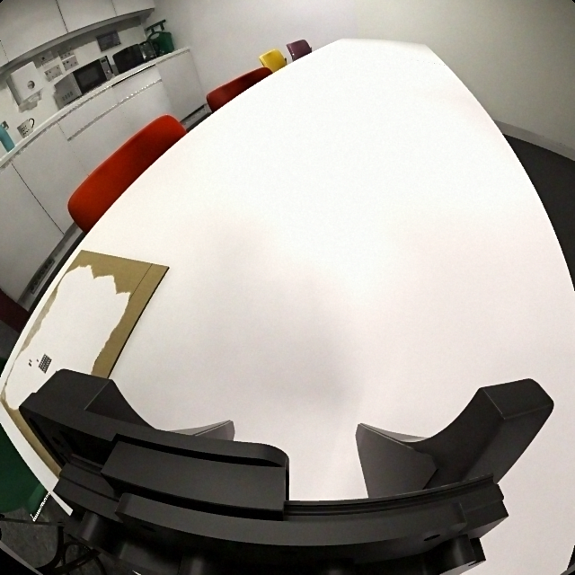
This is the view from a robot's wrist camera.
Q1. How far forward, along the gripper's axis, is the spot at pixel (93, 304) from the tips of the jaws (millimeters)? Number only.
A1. 155

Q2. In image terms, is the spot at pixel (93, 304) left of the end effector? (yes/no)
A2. yes

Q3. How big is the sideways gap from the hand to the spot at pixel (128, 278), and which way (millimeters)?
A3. left by 217

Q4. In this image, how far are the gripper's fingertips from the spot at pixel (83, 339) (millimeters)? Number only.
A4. 284

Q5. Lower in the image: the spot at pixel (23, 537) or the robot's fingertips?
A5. the spot at pixel (23, 537)

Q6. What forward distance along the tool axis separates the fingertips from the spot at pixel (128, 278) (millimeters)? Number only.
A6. 183

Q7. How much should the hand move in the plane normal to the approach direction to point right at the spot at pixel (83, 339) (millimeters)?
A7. left by 259, then down by 29

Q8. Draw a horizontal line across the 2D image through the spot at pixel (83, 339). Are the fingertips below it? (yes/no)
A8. yes

